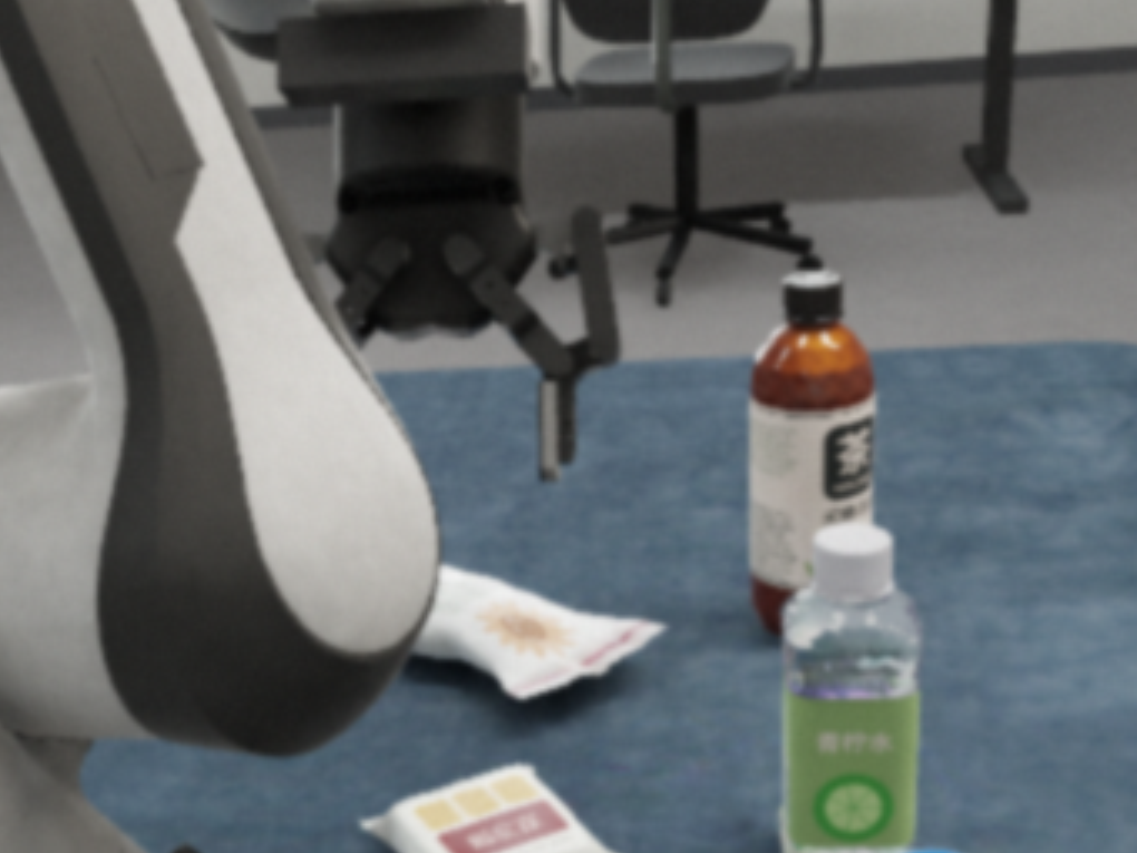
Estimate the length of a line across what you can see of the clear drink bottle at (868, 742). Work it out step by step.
True size ≈ 5.7 cm
Opposite edges: (782, 742), (919, 742)
Apparent size = 919 - 782 = 137 px
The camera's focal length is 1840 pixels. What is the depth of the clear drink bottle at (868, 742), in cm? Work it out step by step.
Depth = focal length × true size / apparent size = 1840 × 5.7 / 137 = 76.6 cm
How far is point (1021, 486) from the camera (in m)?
1.217
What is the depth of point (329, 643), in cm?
42.2
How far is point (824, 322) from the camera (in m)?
0.976
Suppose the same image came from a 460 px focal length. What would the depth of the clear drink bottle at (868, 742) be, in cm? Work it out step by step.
Depth = focal length × true size / apparent size = 460 × 5.7 / 137 = 19.1 cm
